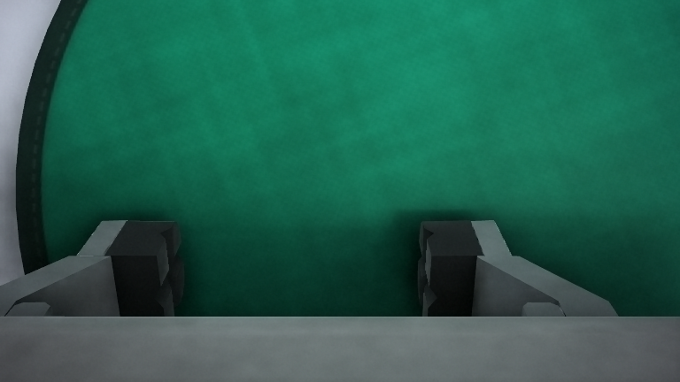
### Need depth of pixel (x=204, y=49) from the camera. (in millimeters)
151 millimeters

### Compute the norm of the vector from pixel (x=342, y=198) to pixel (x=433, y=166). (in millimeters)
21 millimeters

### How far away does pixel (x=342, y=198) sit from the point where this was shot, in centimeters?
14.6 centimeters

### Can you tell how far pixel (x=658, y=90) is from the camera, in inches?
5.8 inches

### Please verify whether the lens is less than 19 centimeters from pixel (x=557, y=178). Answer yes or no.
yes

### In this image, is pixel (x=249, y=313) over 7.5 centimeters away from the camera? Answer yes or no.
yes

